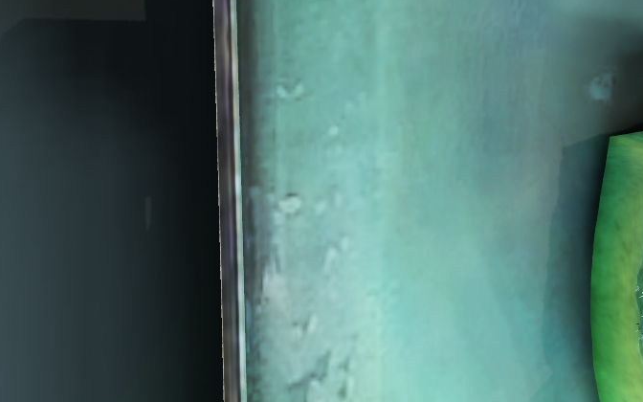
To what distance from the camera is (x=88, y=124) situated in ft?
0.569

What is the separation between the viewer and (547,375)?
180 millimetres

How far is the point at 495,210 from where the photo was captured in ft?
0.581

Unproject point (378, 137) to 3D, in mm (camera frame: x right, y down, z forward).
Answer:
(7, -8, 173)

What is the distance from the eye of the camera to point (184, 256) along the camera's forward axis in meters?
0.177

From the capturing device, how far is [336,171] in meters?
0.173

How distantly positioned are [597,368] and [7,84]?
85 mm

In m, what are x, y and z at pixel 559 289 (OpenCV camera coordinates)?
(0.031, 0.012, 0.180)

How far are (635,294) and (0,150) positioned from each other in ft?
0.267

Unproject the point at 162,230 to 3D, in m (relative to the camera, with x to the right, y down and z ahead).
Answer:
(-0.021, 0.004, 0.176)

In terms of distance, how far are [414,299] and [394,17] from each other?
3.6 centimetres

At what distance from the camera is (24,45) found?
17.1cm

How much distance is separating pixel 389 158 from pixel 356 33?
0.054 feet

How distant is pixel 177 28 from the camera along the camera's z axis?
17.5cm

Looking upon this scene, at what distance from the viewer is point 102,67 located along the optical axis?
173 millimetres

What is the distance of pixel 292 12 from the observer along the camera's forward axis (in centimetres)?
17.0

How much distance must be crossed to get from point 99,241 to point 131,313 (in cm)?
1.0
